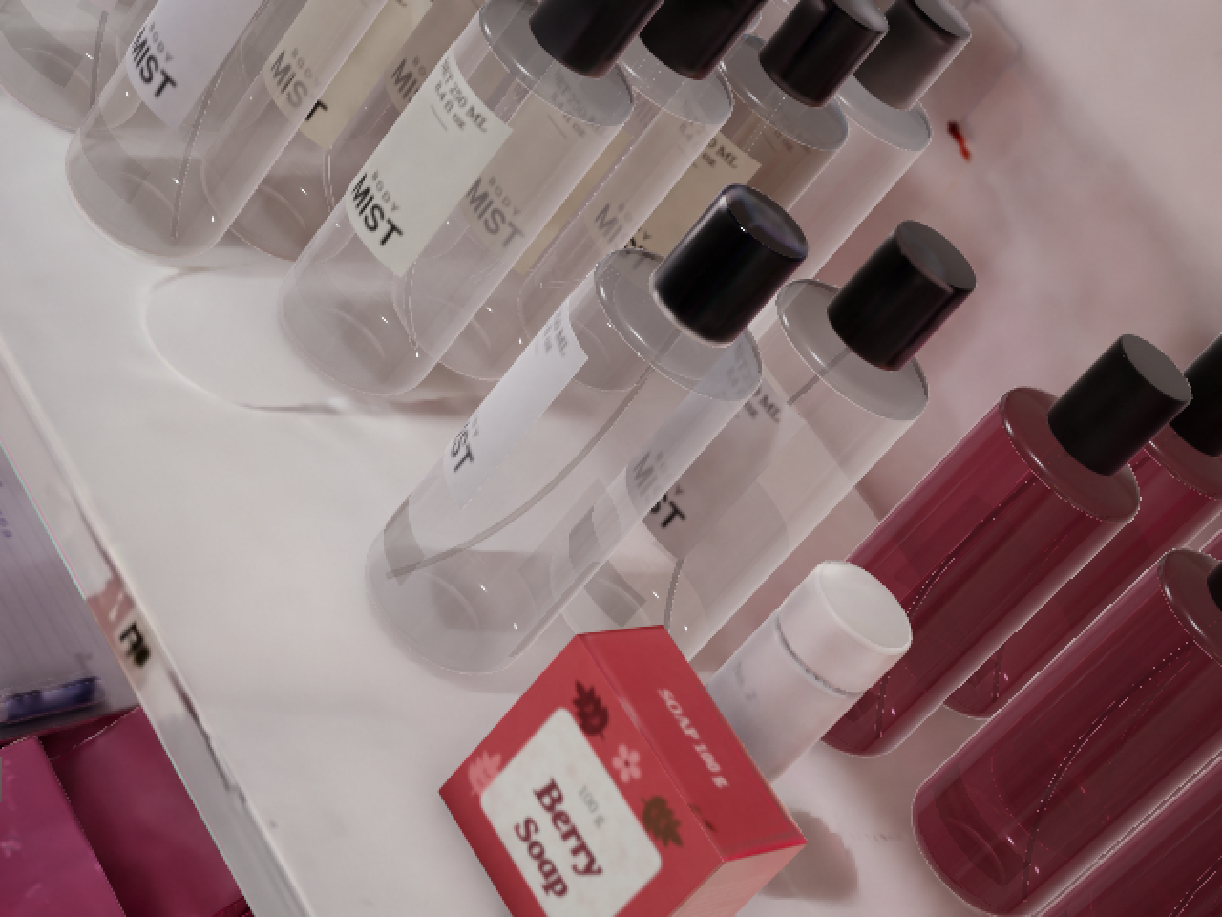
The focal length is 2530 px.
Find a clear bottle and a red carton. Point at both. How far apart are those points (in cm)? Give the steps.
Clear bottle: pixel (149, 167), depth ≈ 74.8 cm
Red carton: pixel (604, 721), depth ≈ 64.1 cm
Gap in the image plane ≈ 20.3 cm
Depth gap = 74.8 - 64.1 = 10.7 cm
Distance = sqrt(gap in the image plane^2 + depth gap^2) = sqrt(20.3^2 + 10.7^2) = 22.9 cm
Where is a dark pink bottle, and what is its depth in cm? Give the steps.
Position in the image: (1007, 782)
Edges: (1036, 674), (1159, 804)
Size in pixels = sqrt((1159 - 1036)^2 + (804 - 674)^2) = 179 px
True size ≈ 5.3 cm
Depth = focal length * true size / size in pixels = 2530 * 5.3 / 179 = 74.9 cm
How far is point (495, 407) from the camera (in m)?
0.684
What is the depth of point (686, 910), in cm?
63.2
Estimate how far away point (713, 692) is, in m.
0.683
